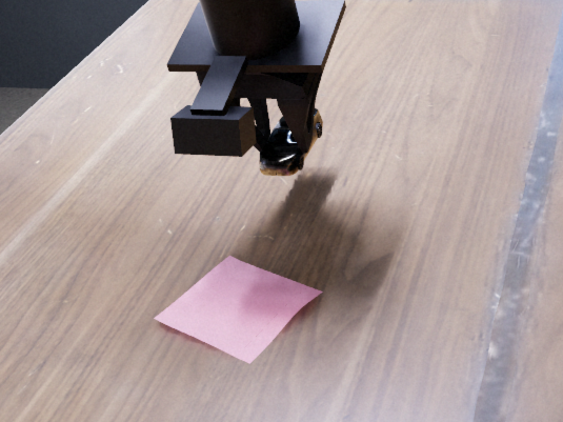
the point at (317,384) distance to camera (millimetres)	559
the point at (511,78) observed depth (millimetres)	837
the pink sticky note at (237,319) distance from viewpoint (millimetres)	615
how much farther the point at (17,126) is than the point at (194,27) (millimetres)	240
